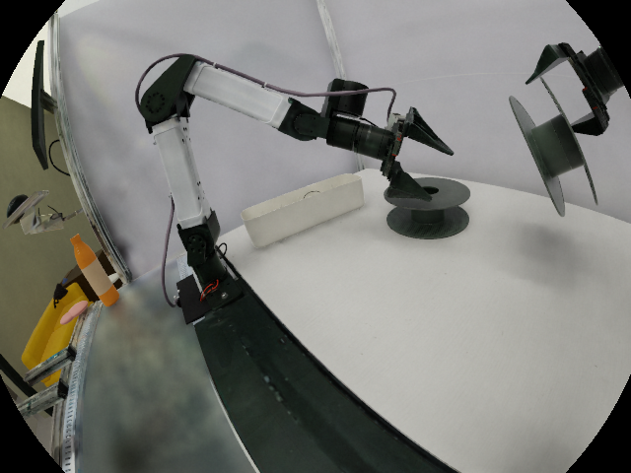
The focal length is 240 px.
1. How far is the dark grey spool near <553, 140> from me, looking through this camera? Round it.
0.18 m.
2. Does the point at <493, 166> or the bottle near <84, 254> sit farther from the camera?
The point at <493, 166>.
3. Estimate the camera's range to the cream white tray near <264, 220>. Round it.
0.54 m.
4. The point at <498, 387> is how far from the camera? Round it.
0.16 m.
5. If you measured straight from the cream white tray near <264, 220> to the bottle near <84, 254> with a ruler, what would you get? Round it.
0.51 m.
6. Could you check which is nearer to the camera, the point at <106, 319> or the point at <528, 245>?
The point at <528, 245>.
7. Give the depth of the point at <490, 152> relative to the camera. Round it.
0.58 m.
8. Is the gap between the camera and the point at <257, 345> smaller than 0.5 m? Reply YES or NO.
YES.
